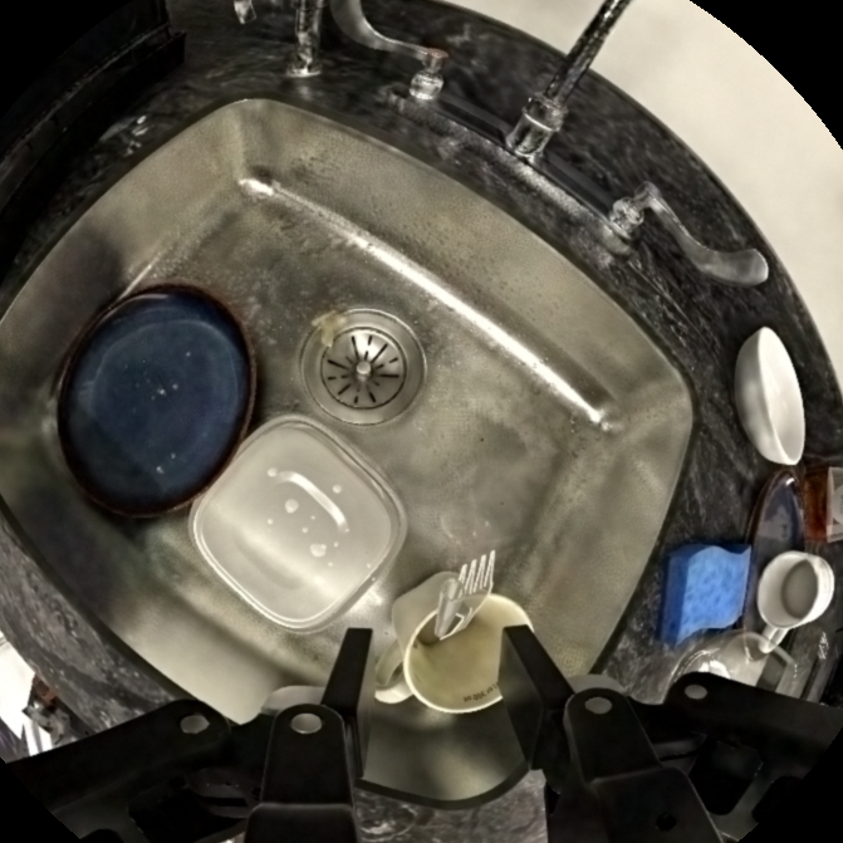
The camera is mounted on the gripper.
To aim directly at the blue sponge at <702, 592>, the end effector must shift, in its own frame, down.
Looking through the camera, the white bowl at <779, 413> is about 249 millimetres away.
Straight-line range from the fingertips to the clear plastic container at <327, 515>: 180 millimetres.
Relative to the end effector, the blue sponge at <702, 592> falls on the right.
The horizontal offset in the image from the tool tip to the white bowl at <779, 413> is 408 millimetres right.
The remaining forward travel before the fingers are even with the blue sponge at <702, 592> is 102 millimetres.
